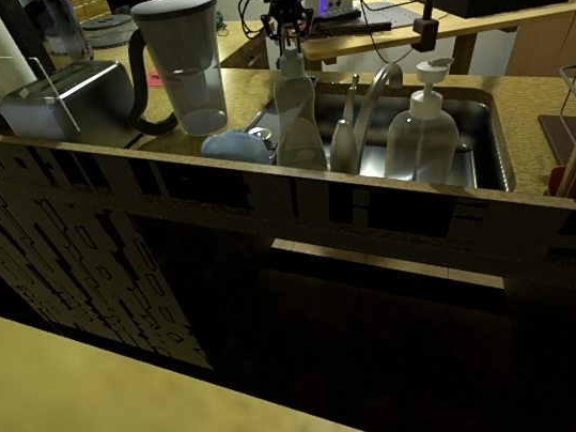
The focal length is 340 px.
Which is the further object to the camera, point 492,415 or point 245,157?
point 492,415

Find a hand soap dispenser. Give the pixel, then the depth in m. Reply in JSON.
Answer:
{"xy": [430, 133], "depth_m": 0.440}

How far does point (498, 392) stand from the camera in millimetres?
1123

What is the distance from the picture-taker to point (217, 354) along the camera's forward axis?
3.762ft

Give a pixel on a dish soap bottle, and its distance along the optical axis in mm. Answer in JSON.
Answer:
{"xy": [296, 149], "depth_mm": 507}

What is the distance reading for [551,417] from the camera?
812 mm

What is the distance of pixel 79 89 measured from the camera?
0.639 m

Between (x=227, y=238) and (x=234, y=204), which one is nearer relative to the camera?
(x=234, y=204)

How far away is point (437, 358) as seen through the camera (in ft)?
4.004

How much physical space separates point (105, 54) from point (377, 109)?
113.1cm

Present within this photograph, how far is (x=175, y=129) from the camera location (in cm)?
82.7

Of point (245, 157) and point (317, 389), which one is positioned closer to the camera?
point (245, 157)

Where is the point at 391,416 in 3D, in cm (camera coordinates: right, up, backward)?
(32.6, -62.9, -110.7)

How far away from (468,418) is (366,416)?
0.312m

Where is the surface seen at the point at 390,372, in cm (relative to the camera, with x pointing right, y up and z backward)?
(35.3, -53.7, -120.4)

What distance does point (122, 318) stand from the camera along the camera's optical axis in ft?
3.535

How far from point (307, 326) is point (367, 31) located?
113.0cm

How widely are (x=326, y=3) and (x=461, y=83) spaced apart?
698 mm

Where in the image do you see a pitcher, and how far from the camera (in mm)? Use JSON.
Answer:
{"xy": [184, 65], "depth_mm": 677}

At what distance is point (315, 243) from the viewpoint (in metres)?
0.562
